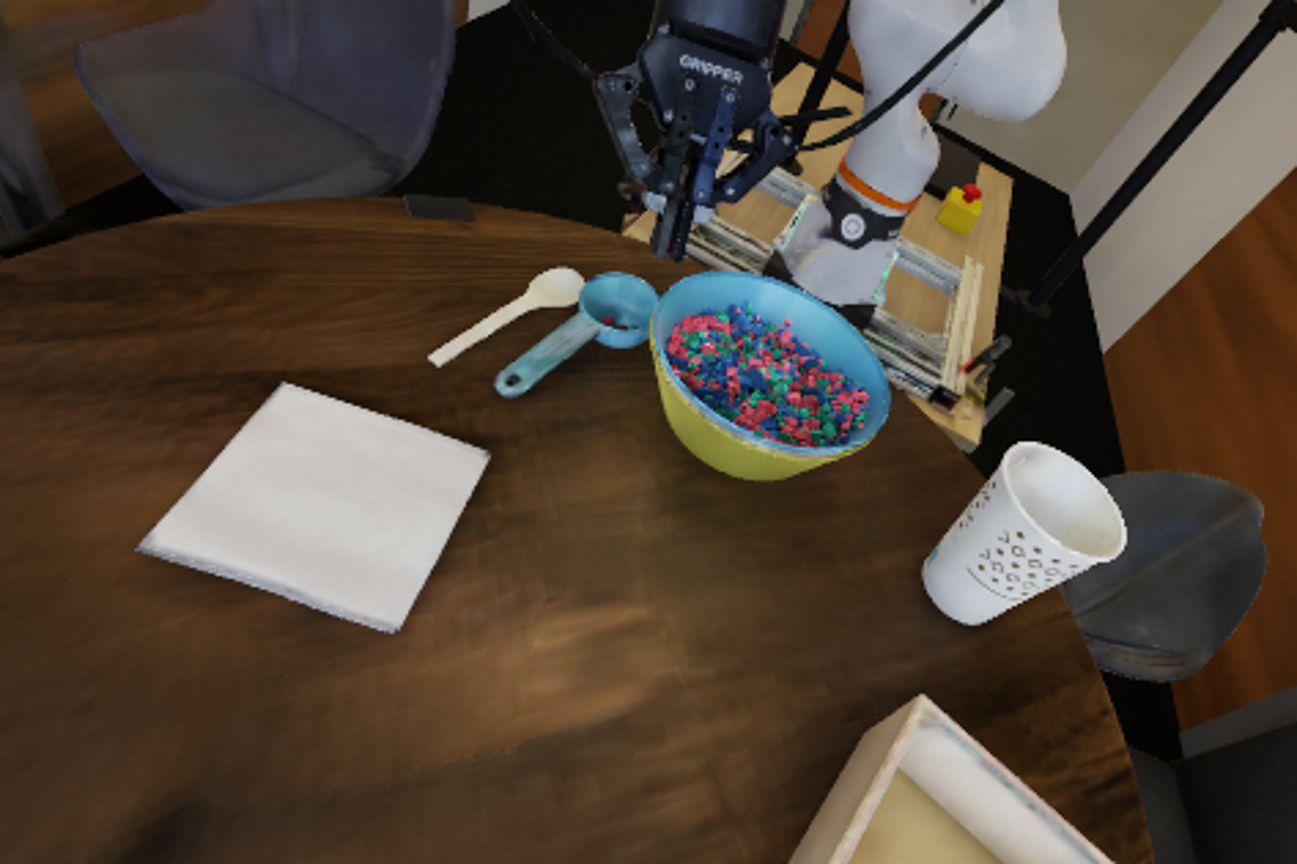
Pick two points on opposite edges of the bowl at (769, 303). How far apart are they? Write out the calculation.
Real span ~ 17.4 cm
Edges: (664, 293), (874, 433)
Span in the image = sqrt((874 - 664)**2 + (433 - 293)**2) = 252 px
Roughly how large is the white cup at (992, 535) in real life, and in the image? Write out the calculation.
Real span ~ 13.0 cm
Edges: (921, 570), (1101, 484)
Span in the image = sqrt((1101 - 921)**2 + (570 - 484)**2) = 199 px
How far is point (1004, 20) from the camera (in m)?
0.748
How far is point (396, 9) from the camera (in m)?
1.622
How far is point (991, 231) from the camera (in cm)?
150.6
